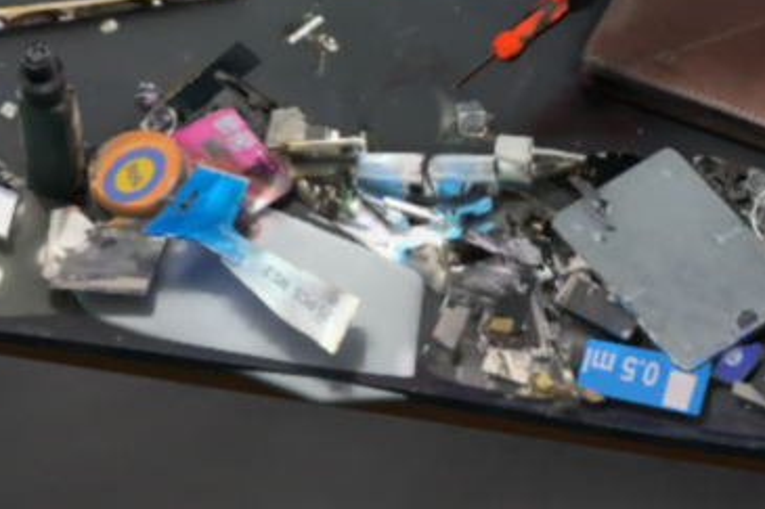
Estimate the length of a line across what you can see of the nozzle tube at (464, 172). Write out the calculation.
Physical size ≈ 10.6 cm
Edges: (356, 187), (586, 156)
Apparent size = √((586 - 356)² + (187 - 156)²) = 232 px
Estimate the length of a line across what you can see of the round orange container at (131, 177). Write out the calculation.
Physical size ≈ 4.7 cm
Edges: (102, 207), (171, 138)
Apparent size = √((171 - 102)² + (207 - 138)²) = 98 px
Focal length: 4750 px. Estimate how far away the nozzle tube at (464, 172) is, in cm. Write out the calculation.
Depth = focal length · physical size / apparent size = 4750 · 10.6 / 232 = 217.0 cm
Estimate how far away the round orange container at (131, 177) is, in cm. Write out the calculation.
Depth = focal length · physical size / apparent size = 4750 · 4.7 / 98 = 227.8 cm
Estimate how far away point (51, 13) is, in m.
2.24
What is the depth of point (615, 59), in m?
2.19
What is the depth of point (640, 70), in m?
2.19
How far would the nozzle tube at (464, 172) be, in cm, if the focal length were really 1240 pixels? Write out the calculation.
Depth = focal length · physical size / apparent size = 1240 · 10.6 / 232 = 56.7 cm
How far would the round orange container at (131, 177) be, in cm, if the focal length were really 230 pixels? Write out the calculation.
Depth = focal length · physical size / apparent size = 230 · 4.7 / 98 = 11.0 cm
